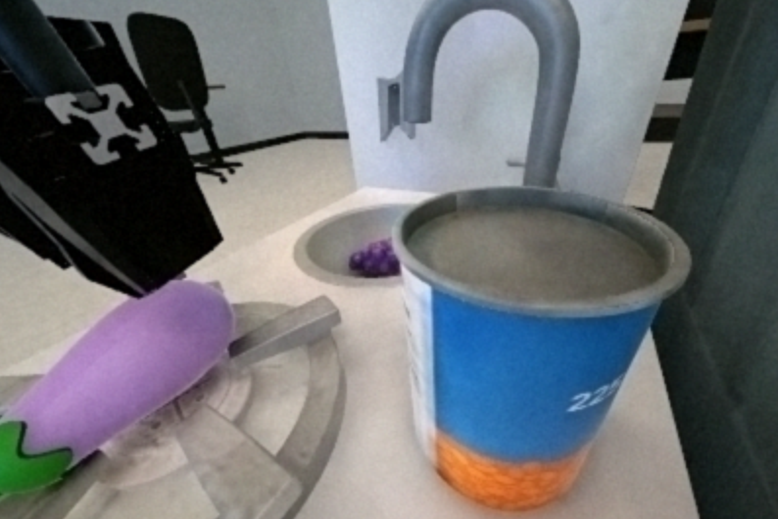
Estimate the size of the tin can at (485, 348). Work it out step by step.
True size ≈ 9.9 cm
Edges: (425, 457), (573, 190)
Size in pixels = √((573 − 425)² + (457 − 190)²) = 305 px
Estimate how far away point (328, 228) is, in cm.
29.6
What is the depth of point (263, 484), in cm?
7.7
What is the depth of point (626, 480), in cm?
9.4
